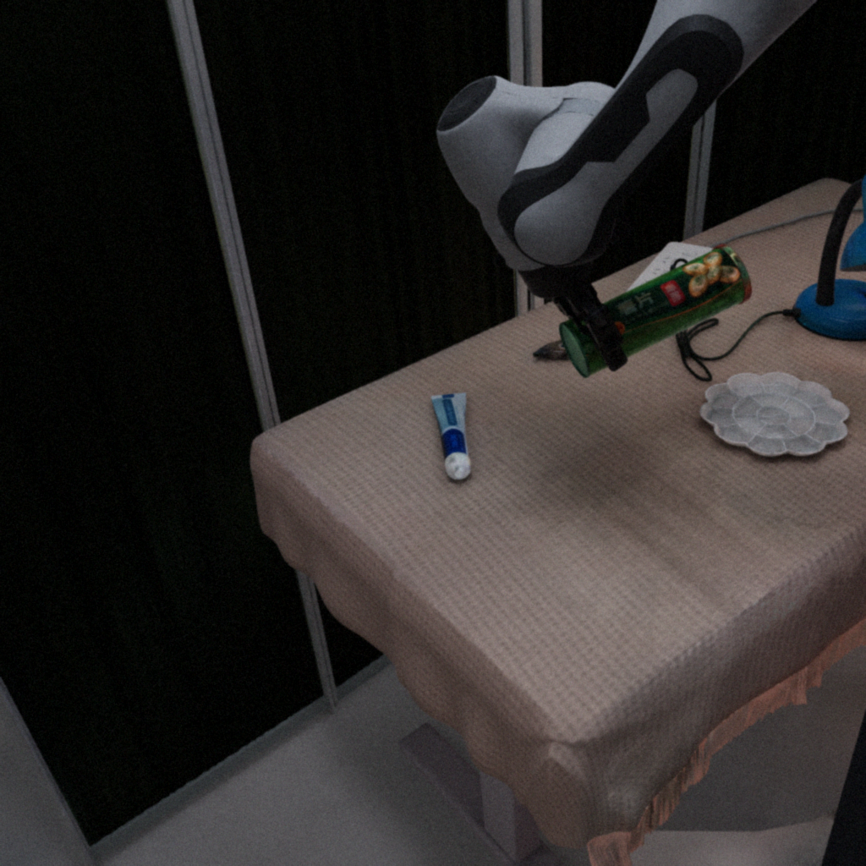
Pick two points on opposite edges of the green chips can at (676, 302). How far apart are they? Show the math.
True size ≈ 6.7 cm
Edge pixels: (663, 274), (689, 327)
Apparent size = √((689 − 663)² + (327 − 274)²) = 59 px
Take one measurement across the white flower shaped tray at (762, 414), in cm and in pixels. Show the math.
True size ≈ 17.9 cm
Edge pixels: (701, 416), (849, 412)
Apparent size = √((849 − 701)² + (416 − 412)²) = 148 px
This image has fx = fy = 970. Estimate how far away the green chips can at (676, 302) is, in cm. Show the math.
Depth = focal length × true size / apparent size = 970 × 6.7 / 59 = 110.2 cm
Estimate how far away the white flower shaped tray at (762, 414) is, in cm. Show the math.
Depth = focal length × true size / apparent size = 970 × 17.9 / 148 = 117.3 cm
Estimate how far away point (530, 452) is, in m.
1.208
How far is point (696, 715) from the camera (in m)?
0.989
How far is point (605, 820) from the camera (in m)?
0.946
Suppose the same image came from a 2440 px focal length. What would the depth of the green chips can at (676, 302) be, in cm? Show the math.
Depth = focal length × true size / apparent size = 2440 × 6.7 / 59 = 277.1 cm
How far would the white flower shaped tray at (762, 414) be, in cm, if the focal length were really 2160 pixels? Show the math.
Depth = focal length × true size / apparent size = 2160 × 17.9 / 148 = 261.2 cm
